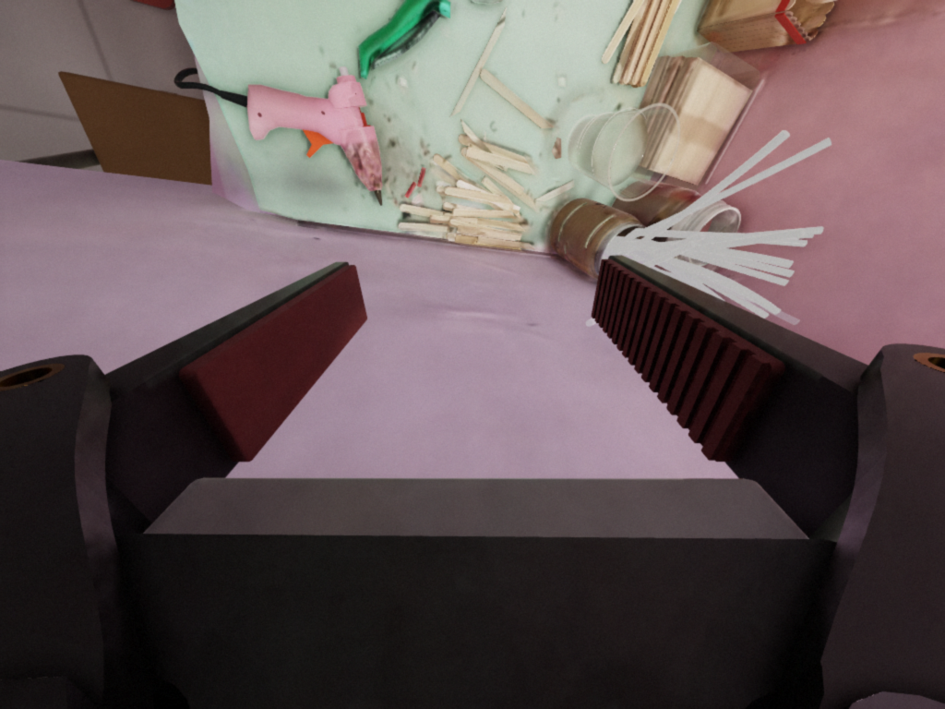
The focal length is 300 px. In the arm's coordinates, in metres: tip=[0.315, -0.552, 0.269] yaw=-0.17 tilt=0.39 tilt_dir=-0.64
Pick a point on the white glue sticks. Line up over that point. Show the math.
White glue sticks: at (711, 246)
Spot straight below the gripper: (386, 166)
Error right in the picture ≈ 0.301 m
Error up in the picture ≈ -0.069 m
Picture right, in the arm's axes = (cos(yaw), sin(yaw)) = (cos(-0.17), sin(-0.17)) = (0.986, -0.169)
Picture up, in the arm's axes = (-sin(yaw), cos(yaw)) = (0.169, 0.986)
Move = error right × picture right + error up × picture up = 0.301 × (0.986, -0.169) + (-0.069) × (0.169, 0.986) = (0.285, -0.119) m
Target = tip + move = (0.315, -0.552) + (0.285, -0.119) = (0.600, -0.671) m
Length of the move = √(0.285² + (-0.119)²) = 0.309 m
Lined up before moving (within 0.02 m)? 0.309 ≥ 0.02, so no
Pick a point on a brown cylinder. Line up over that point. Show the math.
Brown cylinder: at (586, 239)
Spot straight below the gripper: (386, 166)
Error right in the picture ≈ 0.241 m
Error up in the picture ≈ -0.094 m
Picture right, in the arm's axes = (cos(yaw), sin(yaw)) = (cos(-0.17), sin(-0.17)) = (0.986, -0.169)
Picture up, in the arm's axes = (-sin(yaw), cos(yaw)) = (0.169, 0.986)
Move = error right × picture right + error up × picture up = 0.241 × (0.986, -0.169) + (-0.094) × (0.169, 0.986) = (0.222, -0.133) m
Target = tip + move = (0.315, -0.552) + (0.222, -0.133) = (0.537, -0.685) m
Length of the move = √(0.222² + (-0.133)²) = 0.259 m
Lined up before moving (within 0.02 m)? 0.259 ≥ 0.02, so no
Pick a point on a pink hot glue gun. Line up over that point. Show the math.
Pink hot glue gun: at (339, 120)
Spot straight below the gripper: (386, 166)
Error right in the picture ≈ -0.041 m
Error up in the picture ≈ 0.047 m
Picture right, in the arm's axes = (cos(yaw), sin(yaw)) = (cos(-0.17), sin(-0.17)) = (0.986, -0.169)
Picture up, in the arm's axes = (-sin(yaw), cos(yaw)) = (0.169, 0.986)
Move = error right × picture right + error up × picture up = -0.041 × (0.986, -0.169) + 0.047 × (0.169, 0.986) = (-0.032, 0.053) m
Target = tip + move = (0.315, -0.552) + (-0.032, 0.053) = (0.283, -0.499) m
Length of the move = √((-0.032)² + 0.053²) = 0.062 m
Lined up before moving (within 0.02 m)? 0.062 ≥ 0.02, so no
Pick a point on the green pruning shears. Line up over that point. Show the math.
Green pruning shears: at (409, 26)
Spot straight below the gripper: (386, 166)
Error right in the picture ≈ 0.045 m
Error up in the picture ≈ 0.114 m
Picture right, in the arm's axes = (cos(yaw), sin(yaw)) = (cos(-0.17), sin(-0.17)) = (0.986, -0.169)
Picture up, in the arm's axes = (-sin(yaw), cos(yaw)) = (0.169, 0.986)
Move = error right × picture right + error up × picture up = 0.045 × (0.986, -0.169) + 0.114 × (0.169, 0.986) = (0.064, 0.105) m
Target = tip + move = (0.315, -0.552) + (0.064, 0.105) = (0.379, -0.447) m
Length of the move = √(0.064² + 0.105²) = 0.123 m
Lined up before moving (within 0.02 m)? 0.123 ≥ 0.02, so no
